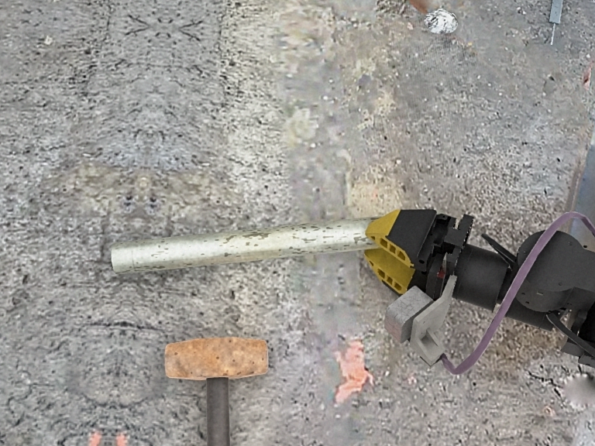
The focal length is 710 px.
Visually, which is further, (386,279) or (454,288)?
(386,279)

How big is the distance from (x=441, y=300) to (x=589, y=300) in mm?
126

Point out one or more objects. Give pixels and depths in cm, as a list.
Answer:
- pale speckled pipe [162,259]: 73.5 cm
- rusty brown hammer [214,353]: 70.1 cm
- silver vernier caliper [555,11]: 90.5 cm

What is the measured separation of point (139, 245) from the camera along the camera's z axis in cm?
73.8

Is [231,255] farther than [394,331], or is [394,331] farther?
[231,255]

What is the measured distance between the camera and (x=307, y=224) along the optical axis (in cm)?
74.7

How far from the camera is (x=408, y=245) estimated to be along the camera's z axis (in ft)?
2.263

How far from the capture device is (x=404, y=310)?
66.1cm

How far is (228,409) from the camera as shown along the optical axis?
0.700 meters

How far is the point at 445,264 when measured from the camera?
26.73 inches

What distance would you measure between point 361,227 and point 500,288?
0.497 ft

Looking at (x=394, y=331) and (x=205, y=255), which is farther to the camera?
(x=205, y=255)

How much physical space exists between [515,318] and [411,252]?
0.396ft

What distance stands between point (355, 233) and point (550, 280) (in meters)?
0.208

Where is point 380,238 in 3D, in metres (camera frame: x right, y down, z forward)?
(0.084, 0.015, 0.717)

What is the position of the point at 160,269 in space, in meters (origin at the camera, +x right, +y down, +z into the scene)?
(-0.144, 0.049, 0.748)

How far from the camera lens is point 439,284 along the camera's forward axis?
2.289 feet

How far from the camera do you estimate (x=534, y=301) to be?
2.079ft
